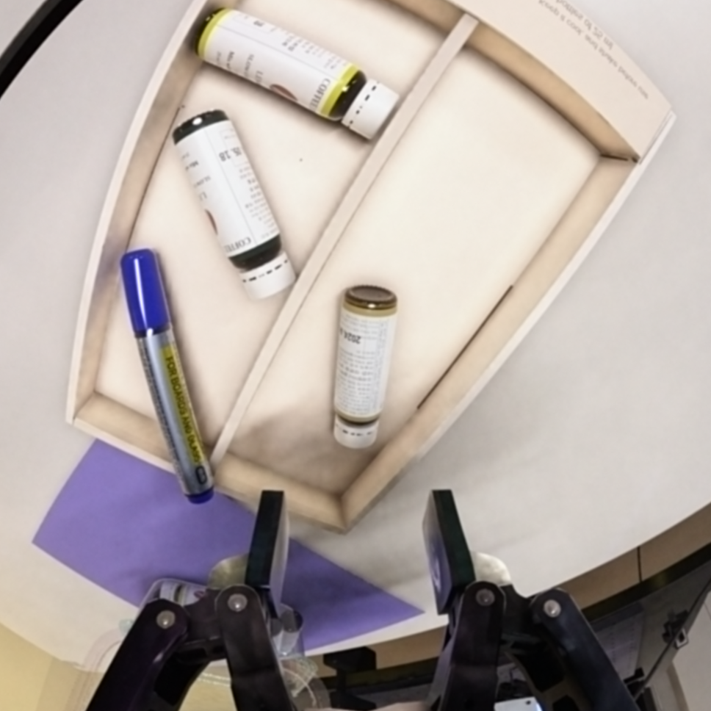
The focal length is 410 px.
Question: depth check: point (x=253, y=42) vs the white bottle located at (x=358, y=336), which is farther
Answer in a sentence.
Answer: Of point (x=253, y=42) and the white bottle located at (x=358, y=336), the more distant from the viewpoint is the white bottle located at (x=358, y=336).

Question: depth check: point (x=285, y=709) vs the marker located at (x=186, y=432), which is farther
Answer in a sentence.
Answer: Of point (x=285, y=709) and the marker located at (x=186, y=432), the more distant from the viewpoint is the marker located at (x=186, y=432).

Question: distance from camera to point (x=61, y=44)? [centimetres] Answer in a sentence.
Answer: From the lens, point (x=61, y=44) is about 11.6 centimetres away.

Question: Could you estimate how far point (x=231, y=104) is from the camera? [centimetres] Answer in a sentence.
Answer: The distance between the lens and point (x=231, y=104) is 14.1 centimetres.

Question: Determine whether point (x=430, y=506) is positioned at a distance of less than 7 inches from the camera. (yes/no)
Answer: Yes

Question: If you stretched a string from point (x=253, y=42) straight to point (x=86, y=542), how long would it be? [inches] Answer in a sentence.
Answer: The Euclidean distance from point (x=253, y=42) to point (x=86, y=542) measures 15.4 inches.

